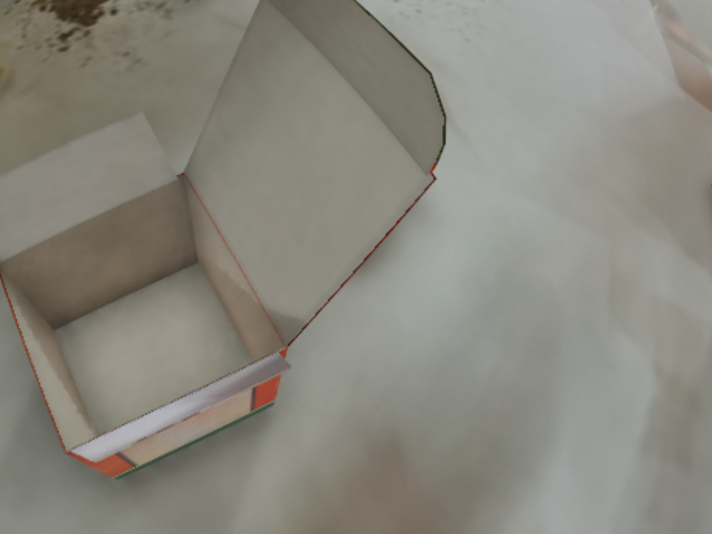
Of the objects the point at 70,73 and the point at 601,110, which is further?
the point at 601,110

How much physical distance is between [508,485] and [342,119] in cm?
11.6

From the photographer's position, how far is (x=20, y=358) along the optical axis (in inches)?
5.55

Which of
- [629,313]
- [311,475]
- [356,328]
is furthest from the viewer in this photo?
[629,313]

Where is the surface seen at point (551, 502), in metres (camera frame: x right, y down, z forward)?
(0.062, 0.066, 0.153)

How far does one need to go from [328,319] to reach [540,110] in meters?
0.136

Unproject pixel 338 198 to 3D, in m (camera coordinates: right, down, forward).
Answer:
(-0.003, -0.011, 0.091)

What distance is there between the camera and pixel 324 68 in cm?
8.8

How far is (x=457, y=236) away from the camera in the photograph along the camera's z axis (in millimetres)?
188

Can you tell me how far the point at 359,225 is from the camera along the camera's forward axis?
89 millimetres

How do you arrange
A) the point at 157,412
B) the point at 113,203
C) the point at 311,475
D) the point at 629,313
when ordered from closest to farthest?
the point at 157,412 < the point at 113,203 < the point at 311,475 < the point at 629,313

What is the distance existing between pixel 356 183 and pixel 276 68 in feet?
0.087

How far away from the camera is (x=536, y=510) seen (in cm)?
15.1

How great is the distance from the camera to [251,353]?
0.145 meters

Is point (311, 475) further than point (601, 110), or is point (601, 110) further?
point (601, 110)

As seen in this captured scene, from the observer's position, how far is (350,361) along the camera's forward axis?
6.30 inches

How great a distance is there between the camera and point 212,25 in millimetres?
219

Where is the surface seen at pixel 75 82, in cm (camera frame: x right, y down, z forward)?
(-10.4, -7.6, 19.4)

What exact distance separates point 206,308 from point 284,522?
0.207ft

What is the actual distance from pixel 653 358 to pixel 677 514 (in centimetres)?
5.3

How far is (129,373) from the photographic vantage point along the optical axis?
5.56 inches

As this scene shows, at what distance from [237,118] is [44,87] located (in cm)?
13.6

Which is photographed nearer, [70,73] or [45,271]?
[45,271]
